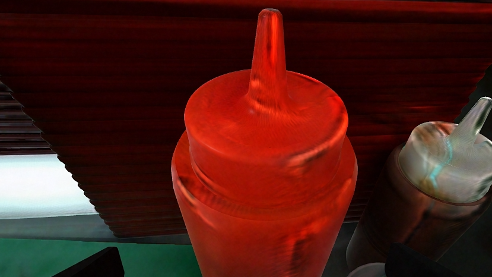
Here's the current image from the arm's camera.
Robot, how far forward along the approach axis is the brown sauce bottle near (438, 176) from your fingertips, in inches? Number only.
2

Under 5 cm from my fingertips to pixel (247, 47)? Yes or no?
no

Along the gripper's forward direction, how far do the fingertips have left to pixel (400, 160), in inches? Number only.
3

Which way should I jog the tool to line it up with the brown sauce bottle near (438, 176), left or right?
right

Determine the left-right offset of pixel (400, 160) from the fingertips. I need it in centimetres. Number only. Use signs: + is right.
10

